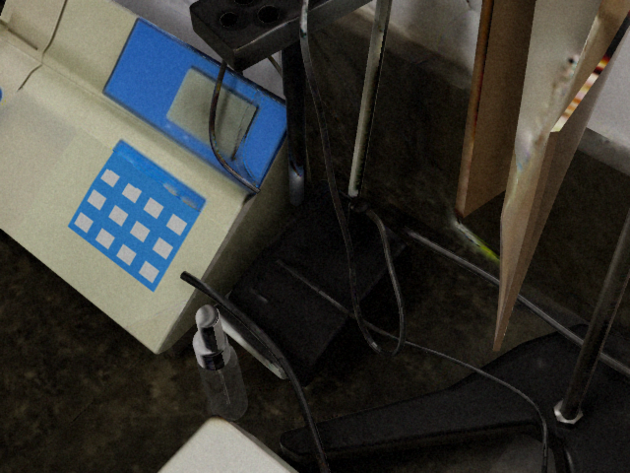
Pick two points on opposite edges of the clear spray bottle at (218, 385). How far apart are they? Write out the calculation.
Real size ≈ 2.5 cm
Edge pixels: (204, 390), (243, 378)
Apparent size = √((243 - 204)² + (390 - 378)²) = 41 px
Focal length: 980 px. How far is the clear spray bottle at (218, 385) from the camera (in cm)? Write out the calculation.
Distance from the camera = focal length × real size / apparent size = 980 × 2.5 / 41 = 59.8 cm
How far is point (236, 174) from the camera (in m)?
0.64
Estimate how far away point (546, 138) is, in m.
0.22
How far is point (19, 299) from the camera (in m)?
0.72
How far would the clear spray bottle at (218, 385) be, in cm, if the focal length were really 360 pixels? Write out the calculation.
Distance from the camera = focal length × real size / apparent size = 360 × 2.5 / 41 = 22.0 cm
